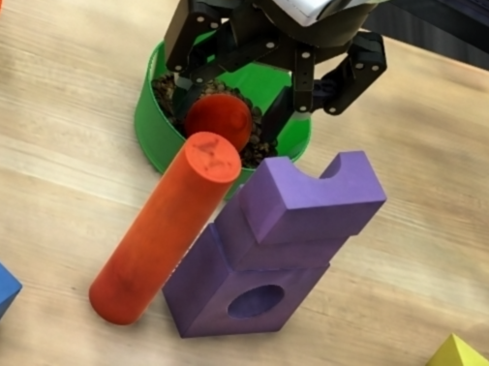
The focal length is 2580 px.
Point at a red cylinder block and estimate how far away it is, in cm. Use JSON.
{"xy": [197, 202], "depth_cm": 151.7}
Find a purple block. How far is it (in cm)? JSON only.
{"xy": [195, 292], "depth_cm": 160.6}
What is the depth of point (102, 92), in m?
1.731
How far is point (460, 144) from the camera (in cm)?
186.0
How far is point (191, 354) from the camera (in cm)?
161.8
